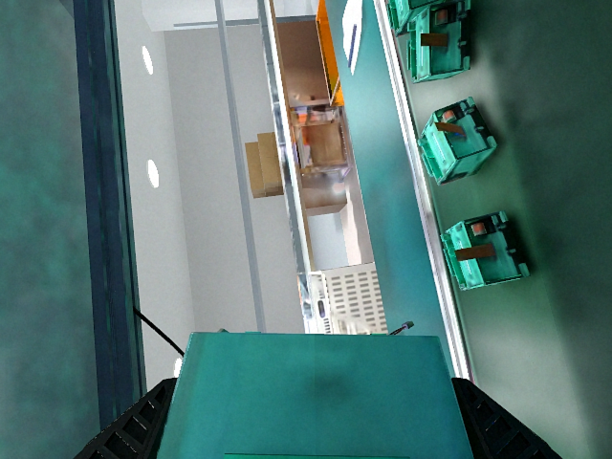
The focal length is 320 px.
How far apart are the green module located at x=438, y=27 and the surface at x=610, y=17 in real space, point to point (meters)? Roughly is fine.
0.17 m.
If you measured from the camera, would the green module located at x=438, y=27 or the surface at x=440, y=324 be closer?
The green module located at x=438, y=27.
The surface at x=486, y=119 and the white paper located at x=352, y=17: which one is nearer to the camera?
The surface at x=486, y=119.
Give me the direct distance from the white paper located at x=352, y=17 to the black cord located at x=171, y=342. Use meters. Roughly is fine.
0.74 m.
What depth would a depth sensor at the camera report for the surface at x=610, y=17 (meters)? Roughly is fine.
0.22 m.
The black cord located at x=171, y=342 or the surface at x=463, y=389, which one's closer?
The surface at x=463, y=389.
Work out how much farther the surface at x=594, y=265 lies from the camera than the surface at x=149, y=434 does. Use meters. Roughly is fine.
0.18 m.
